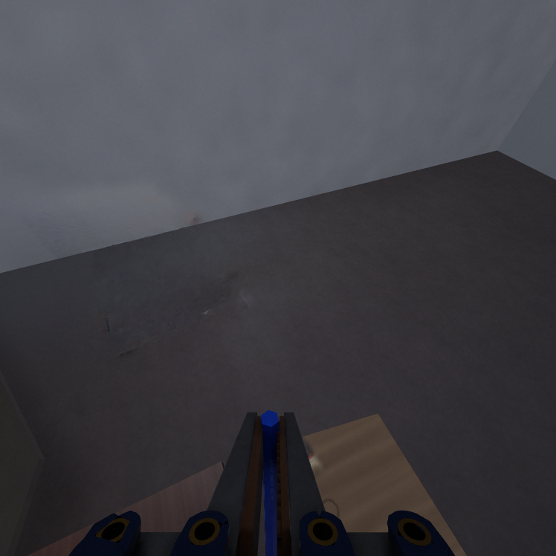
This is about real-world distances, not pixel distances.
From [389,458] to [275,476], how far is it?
0.625 metres

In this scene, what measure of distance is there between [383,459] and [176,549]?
69.2 cm

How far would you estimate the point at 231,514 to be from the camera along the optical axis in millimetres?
60

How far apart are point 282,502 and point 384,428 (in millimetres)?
682

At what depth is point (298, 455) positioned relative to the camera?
82 millimetres

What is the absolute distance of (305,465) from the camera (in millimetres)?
77

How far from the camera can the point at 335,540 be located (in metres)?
0.049

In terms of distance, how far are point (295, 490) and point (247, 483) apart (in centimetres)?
1.4

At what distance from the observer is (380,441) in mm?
595

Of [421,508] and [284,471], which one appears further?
[421,508]

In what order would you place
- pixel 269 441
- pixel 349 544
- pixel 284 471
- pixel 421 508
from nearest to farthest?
pixel 349 544
pixel 284 471
pixel 269 441
pixel 421 508

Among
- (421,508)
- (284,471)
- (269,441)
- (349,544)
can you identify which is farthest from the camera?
(421,508)

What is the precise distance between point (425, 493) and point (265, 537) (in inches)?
23.99

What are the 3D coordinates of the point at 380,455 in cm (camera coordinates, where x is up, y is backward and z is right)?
(-42.1, -57.6, 23.0)

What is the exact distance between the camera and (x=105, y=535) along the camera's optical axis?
2.02 inches

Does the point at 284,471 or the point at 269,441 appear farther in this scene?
the point at 269,441

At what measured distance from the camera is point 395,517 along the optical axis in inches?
2.14

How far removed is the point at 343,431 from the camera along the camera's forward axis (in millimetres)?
604

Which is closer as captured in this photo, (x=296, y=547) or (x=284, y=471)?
(x=296, y=547)

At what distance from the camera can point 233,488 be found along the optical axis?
0.068 metres

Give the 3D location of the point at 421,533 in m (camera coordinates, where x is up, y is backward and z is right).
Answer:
(-0.054, -0.051, 0.029)

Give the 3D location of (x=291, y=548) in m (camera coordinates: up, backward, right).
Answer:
(-0.058, -0.052, 0.003)

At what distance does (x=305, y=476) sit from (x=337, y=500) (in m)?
0.622
